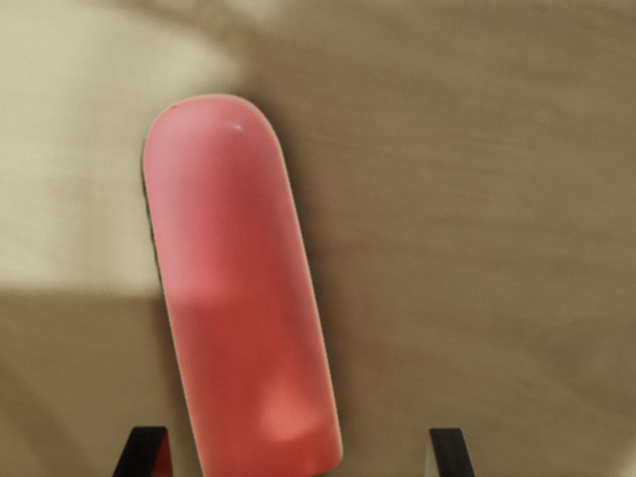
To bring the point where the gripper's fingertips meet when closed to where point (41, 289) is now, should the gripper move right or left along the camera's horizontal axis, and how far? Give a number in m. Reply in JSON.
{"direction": "left", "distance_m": 0.075}

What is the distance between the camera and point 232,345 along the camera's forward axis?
0.170 metres

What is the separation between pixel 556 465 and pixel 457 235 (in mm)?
90

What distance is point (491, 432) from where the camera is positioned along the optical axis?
0.206 m

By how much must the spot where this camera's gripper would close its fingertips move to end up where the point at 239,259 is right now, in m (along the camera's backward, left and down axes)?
(-0.014, 0.015, -0.043)

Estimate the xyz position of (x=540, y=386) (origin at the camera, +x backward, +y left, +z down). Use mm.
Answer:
(-199, -68, 45)

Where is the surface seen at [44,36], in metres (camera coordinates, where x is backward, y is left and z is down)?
(-0.159, 0.067, -0.050)

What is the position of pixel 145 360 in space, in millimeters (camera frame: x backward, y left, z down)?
(-194, 52, 36)

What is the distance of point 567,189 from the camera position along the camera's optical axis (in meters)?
0.175

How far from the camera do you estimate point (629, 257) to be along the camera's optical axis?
183 millimetres

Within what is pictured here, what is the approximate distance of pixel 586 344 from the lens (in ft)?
0.635

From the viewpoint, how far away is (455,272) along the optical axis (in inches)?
7.25

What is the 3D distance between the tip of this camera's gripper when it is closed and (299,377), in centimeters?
2.9

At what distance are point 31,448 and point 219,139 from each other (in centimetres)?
12.6

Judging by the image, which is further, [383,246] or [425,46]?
[383,246]

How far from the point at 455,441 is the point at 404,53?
93mm

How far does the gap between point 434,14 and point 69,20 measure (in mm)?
89

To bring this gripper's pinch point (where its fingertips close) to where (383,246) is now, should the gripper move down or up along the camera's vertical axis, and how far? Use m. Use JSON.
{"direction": "up", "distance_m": 0.046}

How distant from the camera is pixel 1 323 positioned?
189 mm

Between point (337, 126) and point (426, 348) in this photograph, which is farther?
point (426, 348)

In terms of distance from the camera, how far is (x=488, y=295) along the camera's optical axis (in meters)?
0.187

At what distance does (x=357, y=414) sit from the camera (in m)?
0.202

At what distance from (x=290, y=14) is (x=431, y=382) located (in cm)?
11.4

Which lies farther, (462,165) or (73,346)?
(73,346)
